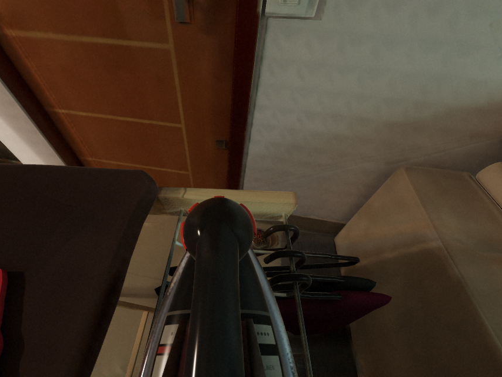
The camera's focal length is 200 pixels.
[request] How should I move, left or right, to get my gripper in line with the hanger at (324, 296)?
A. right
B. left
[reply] A
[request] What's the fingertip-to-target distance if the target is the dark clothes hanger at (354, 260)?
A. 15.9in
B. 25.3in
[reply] A
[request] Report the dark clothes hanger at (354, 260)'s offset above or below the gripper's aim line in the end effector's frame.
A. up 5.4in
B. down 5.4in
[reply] B
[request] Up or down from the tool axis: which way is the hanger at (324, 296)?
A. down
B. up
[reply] A
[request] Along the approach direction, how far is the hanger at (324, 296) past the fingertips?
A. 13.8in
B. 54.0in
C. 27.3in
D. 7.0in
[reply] D
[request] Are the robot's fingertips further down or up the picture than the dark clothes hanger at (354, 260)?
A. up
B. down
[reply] B
